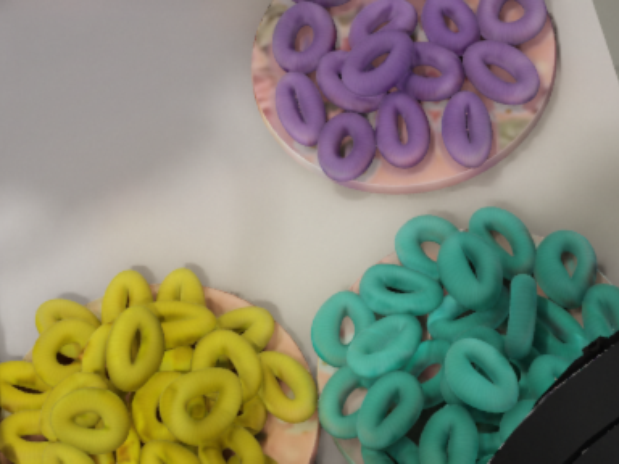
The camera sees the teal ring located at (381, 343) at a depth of 97.8 centimeters.
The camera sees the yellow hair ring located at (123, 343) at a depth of 96.8 centimeters.
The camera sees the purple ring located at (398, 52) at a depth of 102.7 centimeters.
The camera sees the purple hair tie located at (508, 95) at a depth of 102.5 centimeters.
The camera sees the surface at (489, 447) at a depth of 95.9 centimeters.
